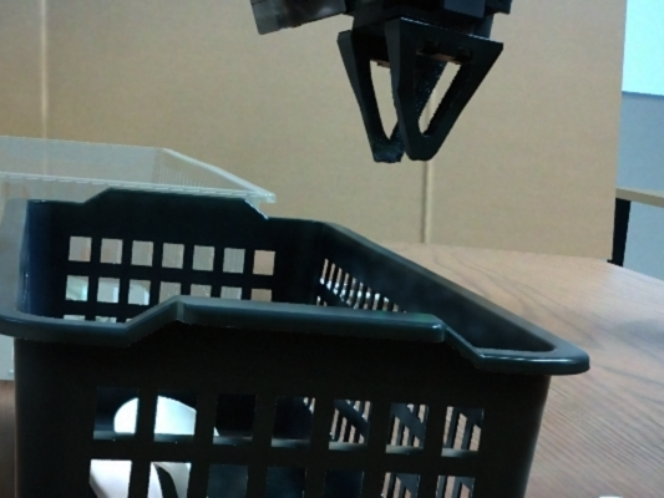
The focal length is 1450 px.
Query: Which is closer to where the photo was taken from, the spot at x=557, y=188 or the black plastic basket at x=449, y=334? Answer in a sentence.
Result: Between the black plastic basket at x=449, y=334 and the spot at x=557, y=188, the nearer to the camera turns out to be the black plastic basket at x=449, y=334.
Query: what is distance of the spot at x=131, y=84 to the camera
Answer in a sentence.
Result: The distance between the camera and the spot at x=131, y=84 comes out to 141.0 centimeters.
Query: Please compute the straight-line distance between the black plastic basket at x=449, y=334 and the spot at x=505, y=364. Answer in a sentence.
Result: A straight line from the black plastic basket at x=449, y=334 to the spot at x=505, y=364 would be 1.4 centimeters long.
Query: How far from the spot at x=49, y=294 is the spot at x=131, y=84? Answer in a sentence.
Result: A straight line from the spot at x=131, y=84 to the spot at x=49, y=294 would be 87.8 centimeters long.
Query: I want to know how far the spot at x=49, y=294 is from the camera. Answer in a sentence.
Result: From the lens, the spot at x=49, y=294 is about 55.4 centimeters away.
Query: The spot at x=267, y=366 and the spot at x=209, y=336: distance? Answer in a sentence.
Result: The direct distance between the spot at x=267, y=366 and the spot at x=209, y=336 works out to 1.3 centimeters.
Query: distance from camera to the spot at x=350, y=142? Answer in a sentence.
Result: In this image, the depth of the spot at x=350, y=142 is roughly 145.7 centimeters.
